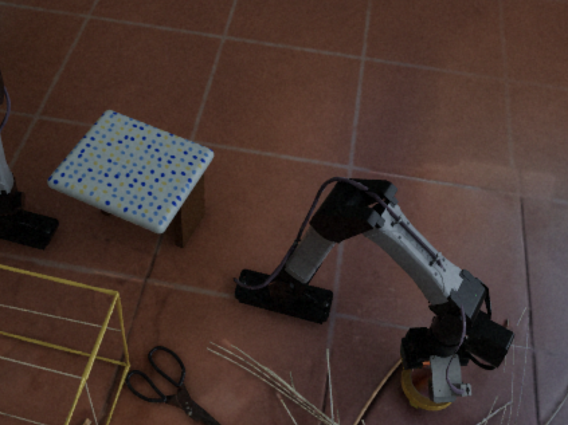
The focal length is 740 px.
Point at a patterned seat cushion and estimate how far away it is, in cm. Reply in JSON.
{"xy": [152, 158], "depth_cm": 147.7}
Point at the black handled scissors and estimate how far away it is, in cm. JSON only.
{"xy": [206, 421], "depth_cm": 136.9}
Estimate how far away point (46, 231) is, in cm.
159.7
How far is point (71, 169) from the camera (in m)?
1.448
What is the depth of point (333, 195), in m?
1.225
